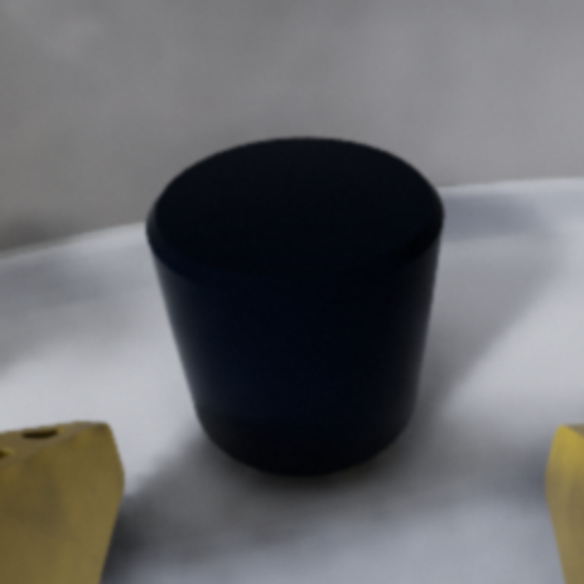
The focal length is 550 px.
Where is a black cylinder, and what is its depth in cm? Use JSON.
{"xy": [297, 252], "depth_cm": 7.8}
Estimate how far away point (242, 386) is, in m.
0.088
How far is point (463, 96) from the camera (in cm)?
15.3
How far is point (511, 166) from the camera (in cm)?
17.4
